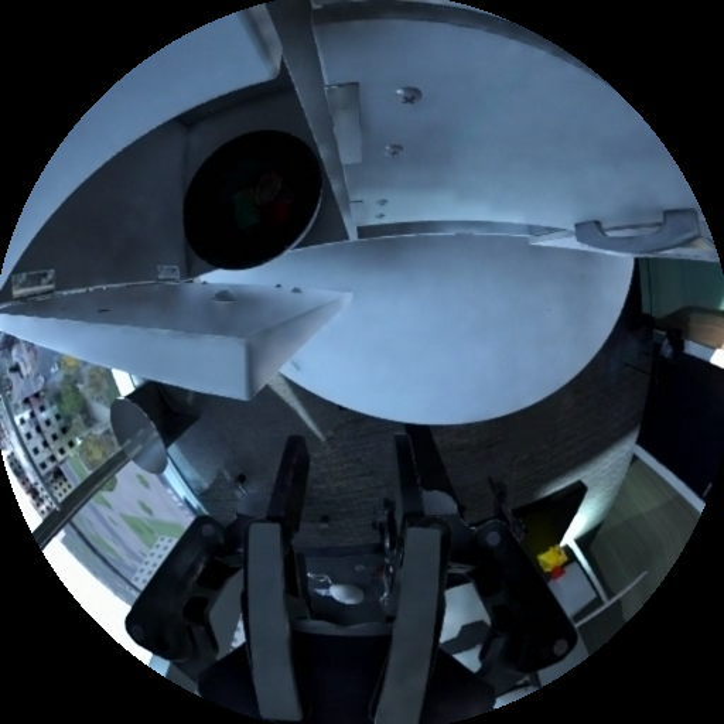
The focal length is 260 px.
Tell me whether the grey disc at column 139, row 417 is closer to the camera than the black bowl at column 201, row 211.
no
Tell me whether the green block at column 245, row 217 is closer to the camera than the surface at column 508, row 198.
no
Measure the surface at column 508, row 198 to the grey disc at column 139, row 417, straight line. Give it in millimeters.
approx. 1456 millimeters
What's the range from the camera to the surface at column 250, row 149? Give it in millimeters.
approx. 212 millimeters
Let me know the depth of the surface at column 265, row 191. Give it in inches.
approx. 9.6 inches
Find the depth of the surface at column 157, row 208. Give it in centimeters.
approx. 21.3 centimeters
